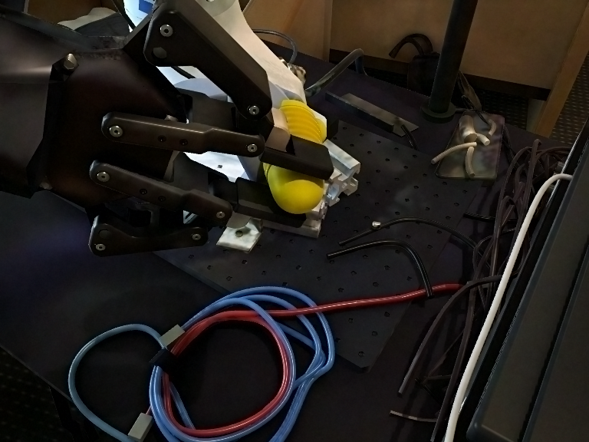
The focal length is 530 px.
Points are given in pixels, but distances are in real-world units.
Please compute the straight-line distance between the spot at (563, 212) and the spot at (450, 323). A rough figure will do.
15 cm
Please compute the straight-line distance between the spot at (502, 321) and the spot at (366, 383). A rough figure will do.
14 cm
Please compute the straight-line distance between the spot at (1, 389) and the spot at (347, 235). A rough figure will do.
100 cm
Checking: how far is the spot at (1, 389) from my camera right now? A rough figure will do.
118 cm
Estimate the camera's range to the spot at (563, 212). A rough figure will do.
44 cm
Estimate the distance from the camera to the spot at (502, 321). A rough figure will do.
41 cm
The spot at (347, 235) is it farther from camera than the spot at (366, 383)?
Yep
